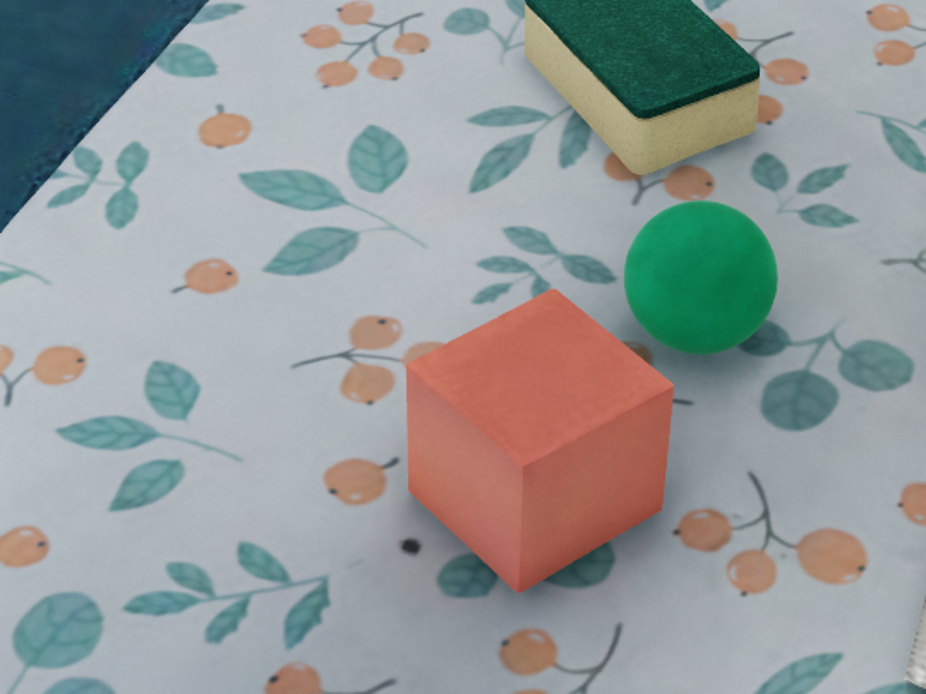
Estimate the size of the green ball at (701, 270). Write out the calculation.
True span ~ 6.2 cm
Edges: (701, 200), (701, 354)
Span in the image = 354 - 200 = 154 px
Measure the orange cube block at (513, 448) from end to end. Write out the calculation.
True span ~ 10.6 cm
Edges: (421, 503), (653, 367)
Span in the image = sqrt((653 - 421)**2 + (503 - 367)**2) = 269 px
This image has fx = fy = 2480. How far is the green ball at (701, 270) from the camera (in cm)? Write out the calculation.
Depth = focal length * true span / span in the image = 2480 * 6.2 / 154 = 99.8 cm
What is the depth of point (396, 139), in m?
1.114
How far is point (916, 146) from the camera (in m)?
1.131
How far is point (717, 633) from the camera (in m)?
0.911
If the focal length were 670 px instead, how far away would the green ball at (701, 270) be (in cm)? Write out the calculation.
Depth = focal length * true span / span in the image = 670 * 6.2 / 154 = 27.0 cm
